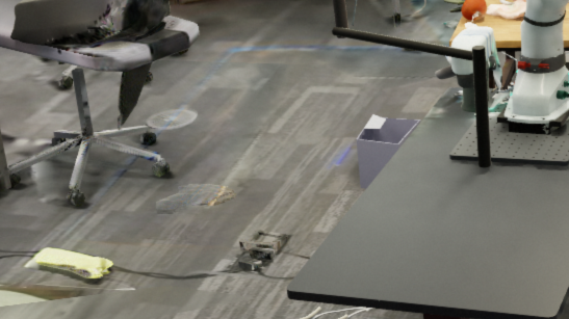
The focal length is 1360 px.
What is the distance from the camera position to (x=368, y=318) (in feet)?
14.072

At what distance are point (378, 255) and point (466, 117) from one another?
31.22 inches

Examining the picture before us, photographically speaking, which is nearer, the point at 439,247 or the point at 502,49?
the point at 439,247

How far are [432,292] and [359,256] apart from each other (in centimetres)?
24.4

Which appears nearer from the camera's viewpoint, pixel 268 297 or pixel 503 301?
pixel 503 301

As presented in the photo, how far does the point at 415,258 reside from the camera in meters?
3.044

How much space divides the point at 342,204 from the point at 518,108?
160.4cm

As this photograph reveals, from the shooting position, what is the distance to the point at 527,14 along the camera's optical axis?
137.82 inches

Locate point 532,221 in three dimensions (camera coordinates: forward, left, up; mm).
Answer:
(3138, -570, -144)

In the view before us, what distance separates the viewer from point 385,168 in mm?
3497

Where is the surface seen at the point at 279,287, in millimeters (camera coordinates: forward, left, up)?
(4538, 17, -426)

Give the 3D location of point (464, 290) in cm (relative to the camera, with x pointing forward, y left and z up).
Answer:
(289.0, -38.2, -27.8)

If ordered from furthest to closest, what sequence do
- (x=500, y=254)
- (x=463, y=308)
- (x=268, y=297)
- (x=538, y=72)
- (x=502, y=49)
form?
(x=268, y=297) → (x=502, y=49) → (x=538, y=72) → (x=500, y=254) → (x=463, y=308)

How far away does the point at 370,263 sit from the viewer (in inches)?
119.93

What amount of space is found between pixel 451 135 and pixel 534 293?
2.855 ft

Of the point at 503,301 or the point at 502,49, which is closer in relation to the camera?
the point at 503,301

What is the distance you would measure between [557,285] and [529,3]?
2.951 feet

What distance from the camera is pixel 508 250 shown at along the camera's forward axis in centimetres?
302.5

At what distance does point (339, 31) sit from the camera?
3.594 metres

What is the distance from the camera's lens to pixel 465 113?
3766mm

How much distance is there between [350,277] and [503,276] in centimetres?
33.5

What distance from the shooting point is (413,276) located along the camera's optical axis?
2.968 meters

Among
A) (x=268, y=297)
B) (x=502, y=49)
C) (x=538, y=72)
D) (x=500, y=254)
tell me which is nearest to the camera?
(x=500, y=254)
